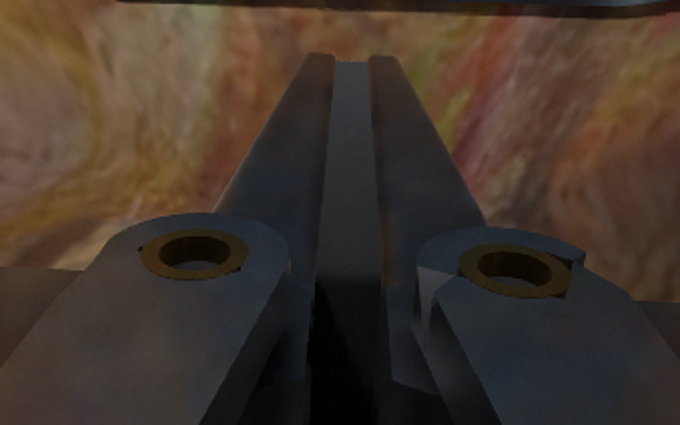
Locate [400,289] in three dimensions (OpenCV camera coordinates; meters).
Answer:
(0.004, 0.005, 0.047)

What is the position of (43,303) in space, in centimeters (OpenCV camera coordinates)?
(-1.8, 0.5, 4.4)

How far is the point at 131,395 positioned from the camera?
3.0 cm

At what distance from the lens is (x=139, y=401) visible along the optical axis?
2.9 cm

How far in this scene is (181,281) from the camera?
0.038m

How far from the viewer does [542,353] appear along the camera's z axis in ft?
0.111

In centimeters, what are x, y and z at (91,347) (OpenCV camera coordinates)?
(-1.1, 0.6, 3.2)

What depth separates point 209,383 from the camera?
3.1cm

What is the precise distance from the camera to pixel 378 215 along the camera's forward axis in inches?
2.34

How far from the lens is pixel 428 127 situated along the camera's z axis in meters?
0.078

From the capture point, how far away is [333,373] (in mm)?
55

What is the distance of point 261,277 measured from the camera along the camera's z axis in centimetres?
3.9
